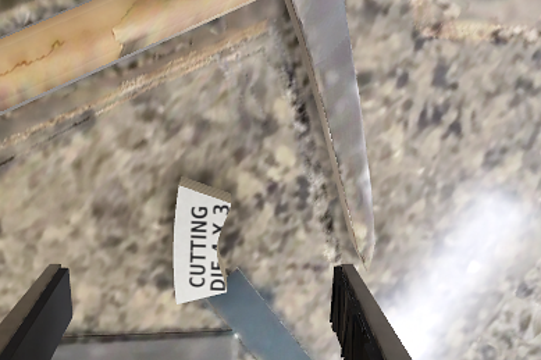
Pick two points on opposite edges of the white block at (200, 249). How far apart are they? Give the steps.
Real size ≈ 5.0 cm
Edges: (198, 298), (203, 183)
Size in the image = √((203 − 198)² + (298 − 183)²) = 115 px
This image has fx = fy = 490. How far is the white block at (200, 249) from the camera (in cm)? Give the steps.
Depth = focal length × real size ÷ size in the image = 490 × 5.0 ÷ 115 = 21.3 cm
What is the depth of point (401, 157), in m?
0.21
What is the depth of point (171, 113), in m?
0.21
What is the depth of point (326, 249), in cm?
22.1
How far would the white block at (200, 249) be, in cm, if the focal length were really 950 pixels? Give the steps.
Depth = focal length × real size ÷ size in the image = 950 × 5.0 ÷ 115 = 41.3 cm
